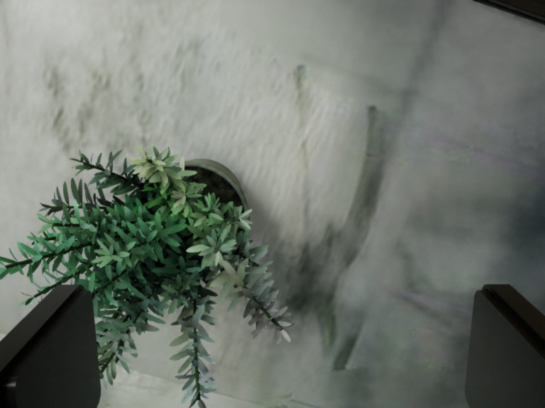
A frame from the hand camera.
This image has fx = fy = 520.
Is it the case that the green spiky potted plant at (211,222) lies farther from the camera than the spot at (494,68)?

No

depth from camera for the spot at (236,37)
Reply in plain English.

About 321 millimeters from the camera.

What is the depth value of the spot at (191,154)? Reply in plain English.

Close to 340 millimeters.

